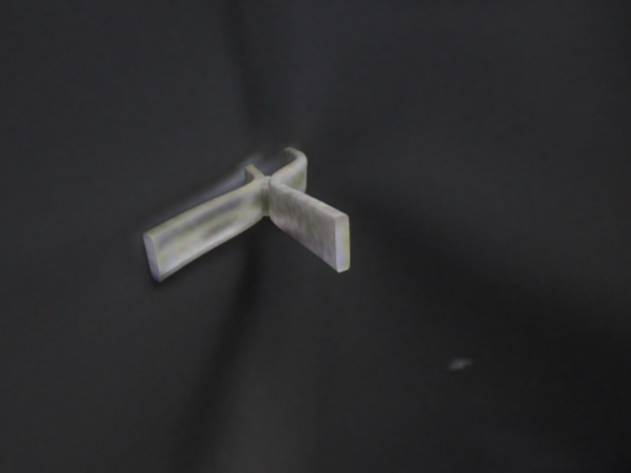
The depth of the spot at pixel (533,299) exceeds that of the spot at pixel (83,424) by seventeen centimetres.
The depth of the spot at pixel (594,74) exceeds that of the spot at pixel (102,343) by seven centimetres.
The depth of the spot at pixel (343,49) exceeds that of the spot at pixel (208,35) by five centimetres.
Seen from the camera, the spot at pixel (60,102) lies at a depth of fourteen centimetres.
